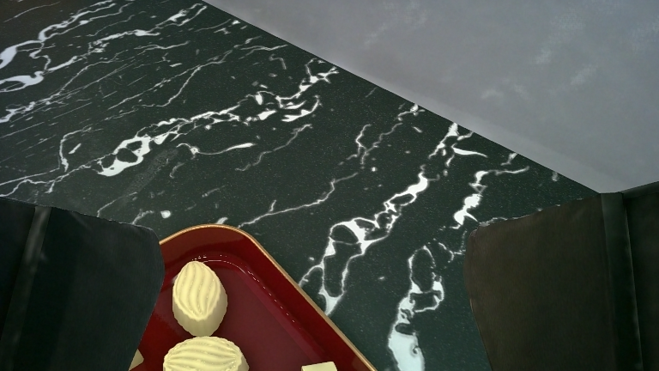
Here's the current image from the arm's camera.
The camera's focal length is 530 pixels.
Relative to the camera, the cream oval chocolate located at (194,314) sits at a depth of 247mm.
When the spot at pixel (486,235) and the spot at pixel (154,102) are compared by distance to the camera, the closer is the spot at pixel (486,235).
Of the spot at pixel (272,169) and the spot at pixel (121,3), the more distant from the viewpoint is the spot at pixel (121,3).
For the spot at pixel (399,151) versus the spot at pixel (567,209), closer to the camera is the spot at pixel (567,209).
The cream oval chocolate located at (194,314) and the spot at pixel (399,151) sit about 178mm from each other.
